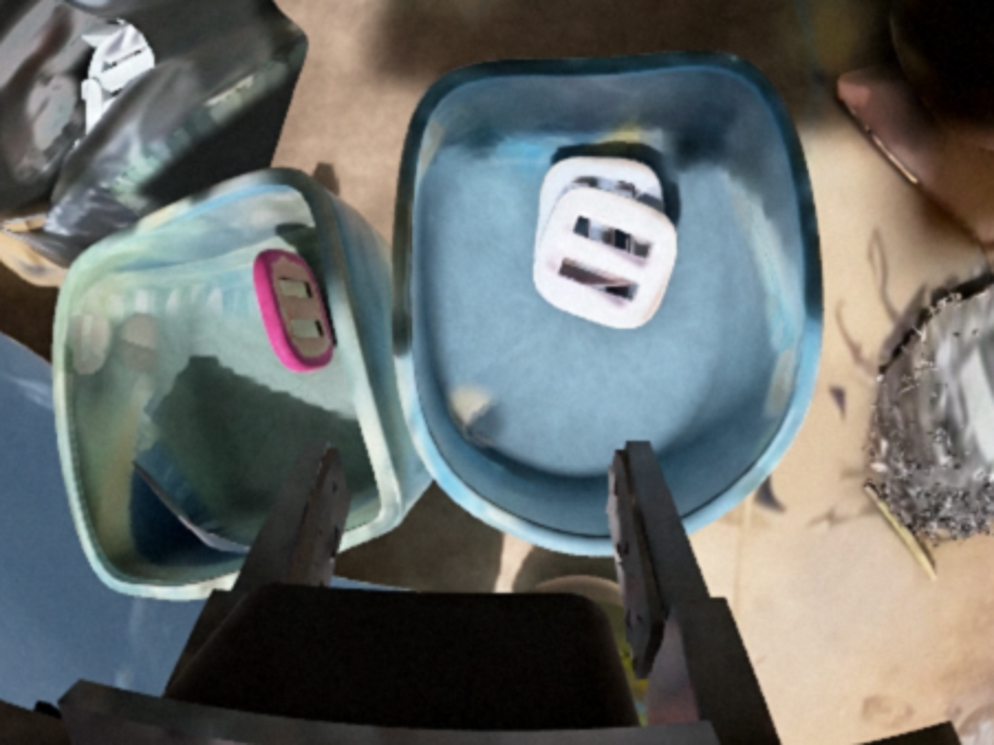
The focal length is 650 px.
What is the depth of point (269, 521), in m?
0.095
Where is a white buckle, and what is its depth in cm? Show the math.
Location: (666, 243)
Opposite edges: (542, 235), (669, 278)
Span in the image = √((669 − 542)² + (278 − 235)²) = 134 px
True span ≈ 4.0 cm
Depth = focal length × true span ÷ span in the image = 650 × 4.0 ÷ 134 = 19.4 cm
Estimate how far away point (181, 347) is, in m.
0.213
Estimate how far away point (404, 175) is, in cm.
15.2
